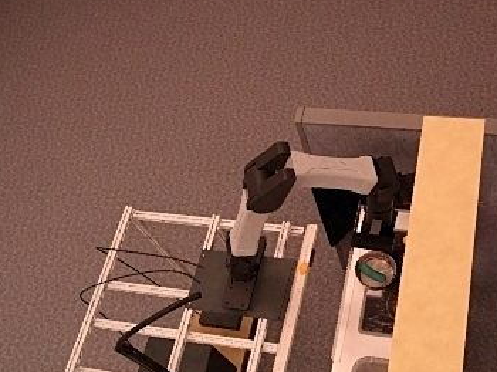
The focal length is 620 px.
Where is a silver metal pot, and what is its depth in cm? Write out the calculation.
Pixel: (378, 257)
Edges: (355, 271), (396, 271)
Apparent size = 396 - 355 = 41 px
Actual size ≈ 9.9 cm
Distance = focal length × actual size / apparent size = 620 × 9.9 / 41 = 149.7 cm
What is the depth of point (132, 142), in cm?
261.9
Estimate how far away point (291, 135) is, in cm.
251.9
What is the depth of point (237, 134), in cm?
256.1
